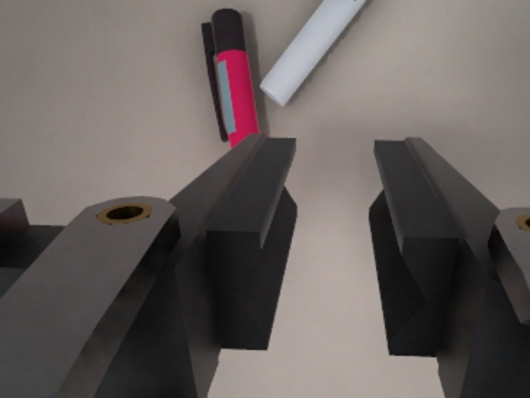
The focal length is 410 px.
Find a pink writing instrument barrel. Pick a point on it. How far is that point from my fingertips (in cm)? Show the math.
Where the fingertips would meet: pixel (334, 181), depth ≈ 10.7 cm
Pink writing instrument barrel: pixel (244, 121), depth ≈ 14.0 cm
Ahead = object depth − fingertip depth = 14.0 − 10.7 = 3.3 cm
Right of the fingertips ≈ -2.9 cm
Down from the fingertips ≈ -2.6 cm
Straight-line distance = √(ahead² + right² + down²) = √(3.3² + (-2.9)² + (-2.6)²) = 5.1 cm
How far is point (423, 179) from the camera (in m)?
0.077
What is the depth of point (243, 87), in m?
0.139
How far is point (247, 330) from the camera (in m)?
0.065
